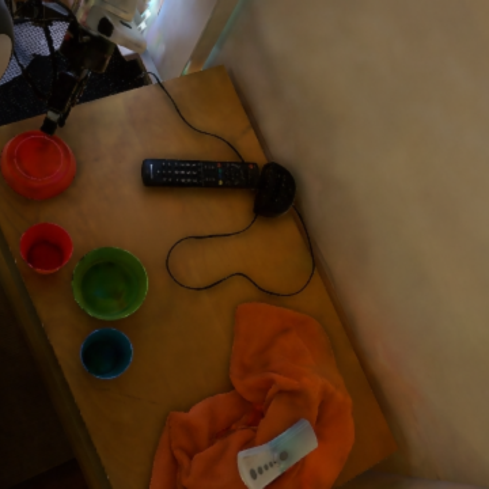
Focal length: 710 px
> Does the green bowl at column 117, row 277 stretch wider than 5.8 centimeters?
Yes.
> Need depth of the red bowl at column 33, row 158 from the camera.
113.1 centimeters.
> Please determine how far apart the green bowl at column 117, row 277 and the red bowl at column 33, row 158 are.
23.4 centimeters.
> How far apart are the black remote at column 238, row 170 and the red cup at column 46, row 253 in real space, point to point?
36.1 centimeters.
> For my depth test, please say which of the black remote at column 238, row 170 and the white remote at column 296, row 442 is the farther object.
The black remote.
